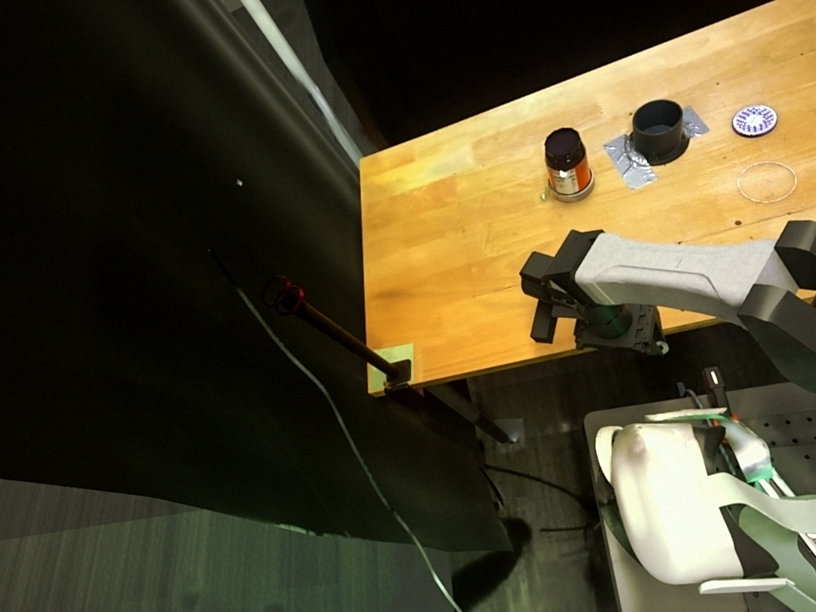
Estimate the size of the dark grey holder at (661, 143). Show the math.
Actual size ~ 11.4 cm
Opposite edges: (642, 105), (679, 157)
Size in the image = sqrt((679 - 642)**2 + (157 - 105)**2) = 64 px
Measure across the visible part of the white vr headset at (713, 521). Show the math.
Actual size ~ 20.2 cm
Opposite edges: (713, 408), (713, 592)
Size in the image = 592 - 408 = 184 px
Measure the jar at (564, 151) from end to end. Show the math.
Actual size ~ 12.4 cm
Opposite edges: (561, 127), (571, 195)
Size in the image = sqrt((571 - 561)**2 + (195 - 127)**2) = 69 px
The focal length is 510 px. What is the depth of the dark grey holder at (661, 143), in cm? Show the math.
Distance from the camera = focal length * actual size / size in the image = 510 * 11.4 / 64 = 90.8 cm
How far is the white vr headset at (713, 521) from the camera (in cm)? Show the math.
Distance from the camera = focal length * actual size / size in the image = 510 * 20.2 / 184 = 56.0 cm
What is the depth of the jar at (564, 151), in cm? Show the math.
Distance from the camera = focal length * actual size / size in the image = 510 * 12.4 / 69 = 91.7 cm
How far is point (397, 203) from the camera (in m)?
1.146
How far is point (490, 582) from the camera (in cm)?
154.1
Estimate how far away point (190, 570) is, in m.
1.967
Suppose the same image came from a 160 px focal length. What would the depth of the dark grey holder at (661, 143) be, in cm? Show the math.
Distance from the camera = focal length * actual size / size in the image = 160 * 11.4 / 64 = 28.5 cm
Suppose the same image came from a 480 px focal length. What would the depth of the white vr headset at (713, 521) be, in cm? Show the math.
Distance from the camera = focal length * actual size / size in the image = 480 * 20.2 / 184 = 52.7 cm
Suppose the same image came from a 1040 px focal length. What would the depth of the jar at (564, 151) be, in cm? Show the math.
Distance from the camera = focal length * actual size / size in the image = 1040 * 12.4 / 69 = 186.9 cm
